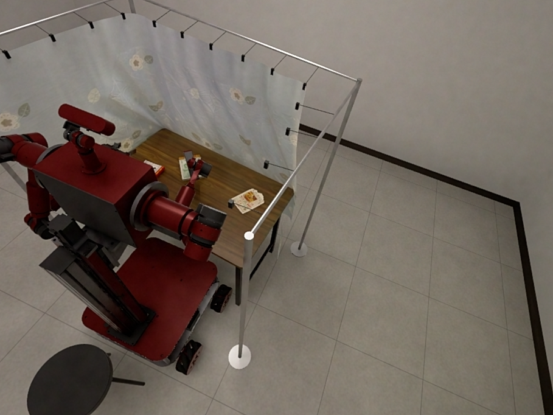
Give me the range from the camera to pixel <249, 372>. (Unit: metres) 1.85 meters
How much further away from here is pixel <225, 202> than pixel <108, 168>? (Unit: metres) 0.73 meters
Which is further off, pixel <350, 5> or pixel <351, 383>? Pixel <350, 5>
distance camera pixel <100, 331>
(Unit: metres) 1.59 meters
Please give distance of pixel <108, 168> from pixel <14, 252>. (Unit: metres) 1.82 meters
Pixel <14, 252> — depth? (Unit: metres) 2.14 meters
